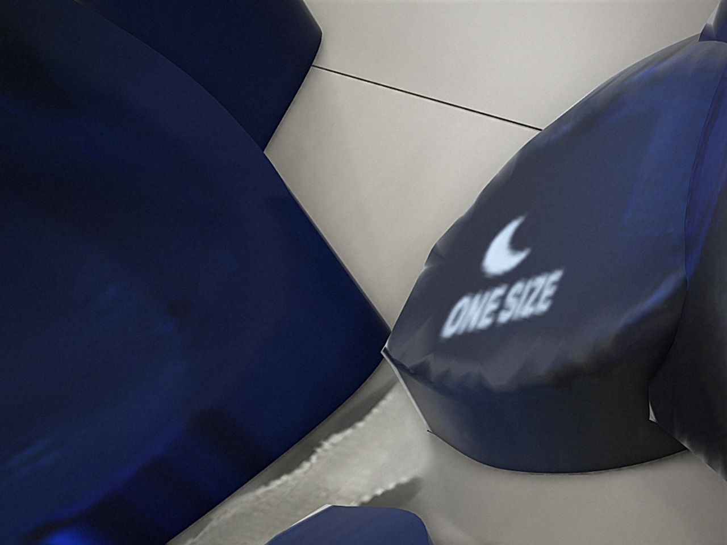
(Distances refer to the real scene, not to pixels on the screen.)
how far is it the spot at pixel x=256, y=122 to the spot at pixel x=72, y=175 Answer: 4.1 inches
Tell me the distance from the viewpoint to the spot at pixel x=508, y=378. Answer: 14.8 inches
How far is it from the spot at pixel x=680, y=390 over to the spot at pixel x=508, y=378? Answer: 1.5 inches
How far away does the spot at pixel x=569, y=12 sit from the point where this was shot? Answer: 20.0 inches
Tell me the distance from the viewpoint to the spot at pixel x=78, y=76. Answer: 16.5 inches
